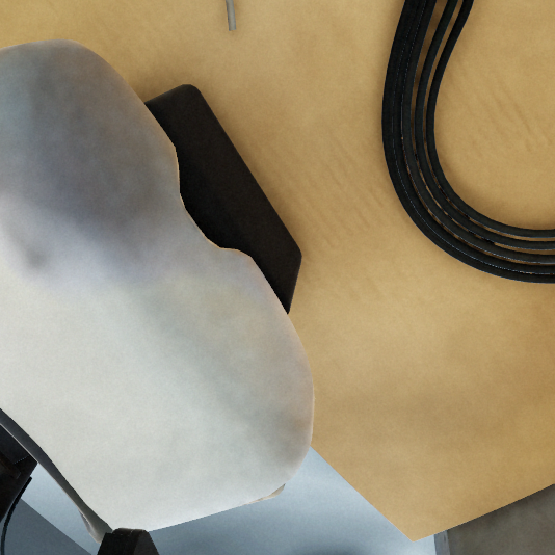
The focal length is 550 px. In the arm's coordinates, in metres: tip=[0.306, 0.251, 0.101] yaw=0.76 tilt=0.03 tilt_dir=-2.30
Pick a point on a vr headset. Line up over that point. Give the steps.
Vr headset: pixel (181, 344)
Spot straight below the gripper: (373, 196)
Offset right in the image ≈ -0.053 m
Offset up in the image ≈ 0.010 m, after correcting for the viewing angle (in raw pixels, the point is below the landing spot)
Image right, in the arm's axes = (cos(yaw), sin(yaw)) = (cos(0.76), sin(0.76)) = (0.725, 0.689)
Image up, in the arm's axes = (-sin(yaw), cos(yaw)) = (-0.689, 0.725)
Move = offset right * image right + offset up * image up = -0.053 * (0.725, 0.689) + 0.010 * (-0.689, 0.725) = (-0.045, -0.029) m
New position = tip + move = (0.306, 0.251) + (-0.045, -0.029) = (0.261, 0.222) m
Length of the move = sqrt((-0.045)^2 + (-0.029)^2) = 0.054 m
Lined up to begin with (within 0.02 m)? 0.054 >= 0.02, so no
